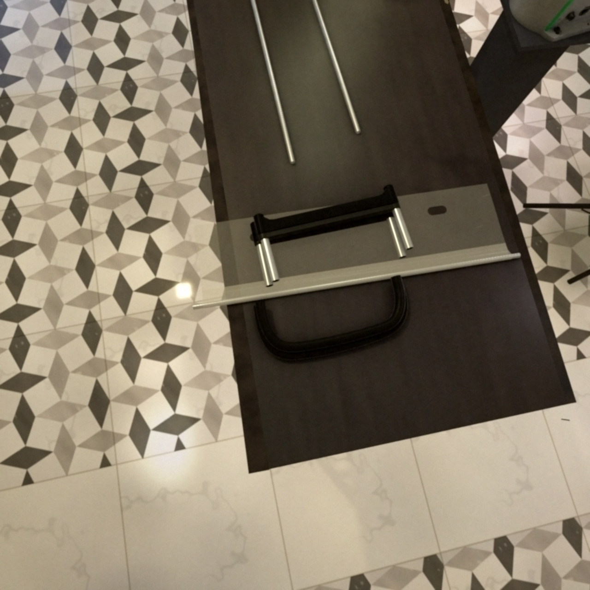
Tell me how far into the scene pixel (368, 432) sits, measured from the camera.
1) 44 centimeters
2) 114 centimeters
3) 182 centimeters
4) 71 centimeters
4) 71 centimeters
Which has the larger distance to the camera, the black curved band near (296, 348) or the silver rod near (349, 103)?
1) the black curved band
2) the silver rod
2) the silver rod
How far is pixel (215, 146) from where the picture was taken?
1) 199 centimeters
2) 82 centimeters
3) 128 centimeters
2) 82 centimeters
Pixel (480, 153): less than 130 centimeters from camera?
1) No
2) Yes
2) Yes
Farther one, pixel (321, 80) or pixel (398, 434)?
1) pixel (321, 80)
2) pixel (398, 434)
1) pixel (321, 80)
